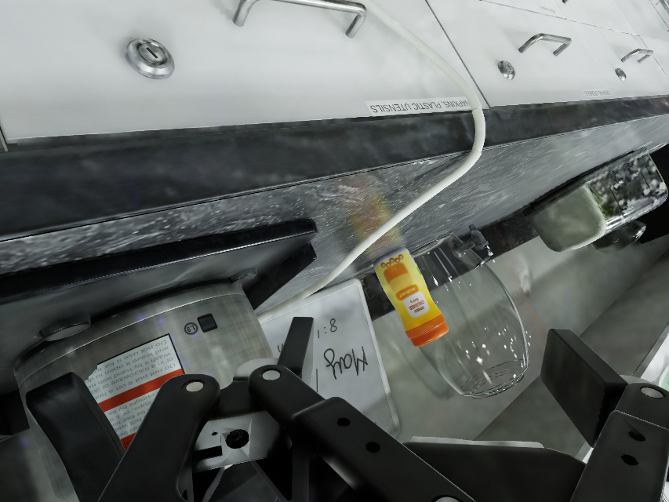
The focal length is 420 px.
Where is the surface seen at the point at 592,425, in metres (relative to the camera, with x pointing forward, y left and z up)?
(0.122, -0.076, -0.051)

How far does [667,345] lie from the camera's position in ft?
3.314

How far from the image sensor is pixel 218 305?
0.975 feet

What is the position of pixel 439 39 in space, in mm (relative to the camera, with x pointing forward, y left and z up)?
(428, -107, 214)

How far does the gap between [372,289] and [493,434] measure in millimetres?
440

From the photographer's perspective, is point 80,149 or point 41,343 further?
point 41,343

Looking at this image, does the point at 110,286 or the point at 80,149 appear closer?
the point at 80,149

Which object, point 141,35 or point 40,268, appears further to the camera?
point 141,35

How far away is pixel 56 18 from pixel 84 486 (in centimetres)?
23.1

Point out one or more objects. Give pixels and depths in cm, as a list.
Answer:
- coffee creamer bottle (409, 289): 73.2 cm
- drawer (615, 56): 75.7 cm
- rounded rectangular box (631, 180): 111.2 cm
- clear container (487, 354): 86.4 cm

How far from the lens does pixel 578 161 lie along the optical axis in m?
0.813

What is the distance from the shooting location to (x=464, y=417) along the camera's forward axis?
102.2 cm

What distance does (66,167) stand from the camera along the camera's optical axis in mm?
184

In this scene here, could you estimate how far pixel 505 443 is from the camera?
93mm

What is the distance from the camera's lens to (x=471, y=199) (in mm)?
625

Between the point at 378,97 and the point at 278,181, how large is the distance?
0.466 ft

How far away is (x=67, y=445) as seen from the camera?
0.204 meters

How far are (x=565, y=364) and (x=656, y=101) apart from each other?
2.832 feet
